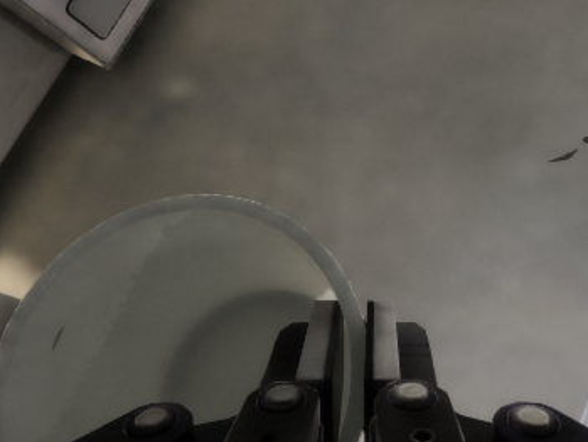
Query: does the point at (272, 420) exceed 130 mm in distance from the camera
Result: no
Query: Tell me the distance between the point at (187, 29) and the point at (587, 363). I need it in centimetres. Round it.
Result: Best guess: 25 cm.
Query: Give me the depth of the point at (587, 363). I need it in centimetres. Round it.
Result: Close to 20 cm.
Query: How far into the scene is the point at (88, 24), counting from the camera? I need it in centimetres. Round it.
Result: Estimated at 28 cm.
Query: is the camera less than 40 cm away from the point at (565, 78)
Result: yes
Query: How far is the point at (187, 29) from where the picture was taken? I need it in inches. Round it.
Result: Depth: 12 in.
